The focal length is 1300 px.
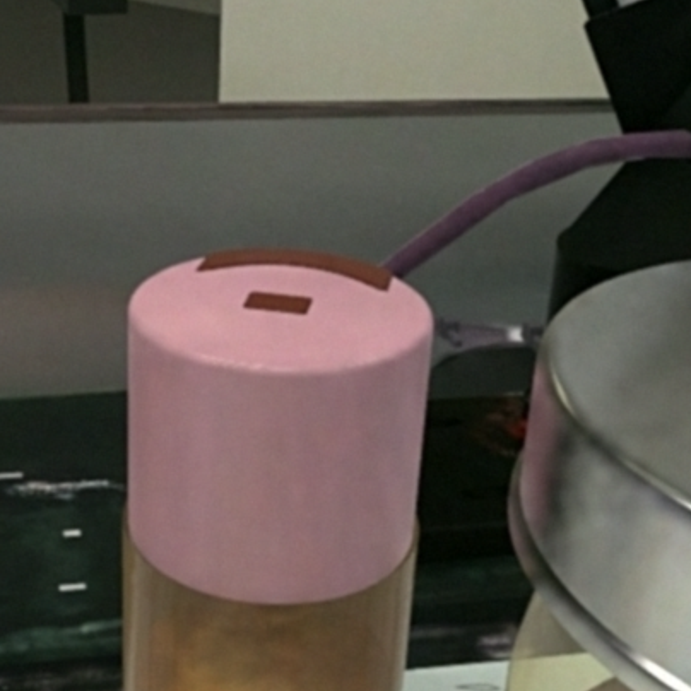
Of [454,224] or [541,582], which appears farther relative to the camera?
[454,224]

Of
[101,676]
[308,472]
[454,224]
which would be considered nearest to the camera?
[308,472]

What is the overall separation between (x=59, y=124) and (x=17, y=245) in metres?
0.197

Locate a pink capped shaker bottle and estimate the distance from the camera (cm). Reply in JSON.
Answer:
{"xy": [265, 688], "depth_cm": 19.5}

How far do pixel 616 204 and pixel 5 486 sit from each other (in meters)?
0.180

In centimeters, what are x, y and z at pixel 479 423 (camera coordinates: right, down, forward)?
(3.9, 2.3, 39.0)

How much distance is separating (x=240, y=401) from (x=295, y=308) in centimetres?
2.0

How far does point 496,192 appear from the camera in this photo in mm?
317

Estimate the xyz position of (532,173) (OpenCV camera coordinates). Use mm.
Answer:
(44, -41, 313)

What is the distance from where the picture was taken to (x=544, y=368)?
95mm

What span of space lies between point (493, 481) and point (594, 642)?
0.900ft

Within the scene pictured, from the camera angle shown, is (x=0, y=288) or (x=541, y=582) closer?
(x=541, y=582)

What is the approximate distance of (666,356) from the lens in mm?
98

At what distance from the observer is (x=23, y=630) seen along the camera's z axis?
30.2cm

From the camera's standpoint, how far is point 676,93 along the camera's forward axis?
1.030 ft

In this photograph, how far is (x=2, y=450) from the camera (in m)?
0.375

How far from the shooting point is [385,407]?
0.184 m

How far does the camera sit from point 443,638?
326mm
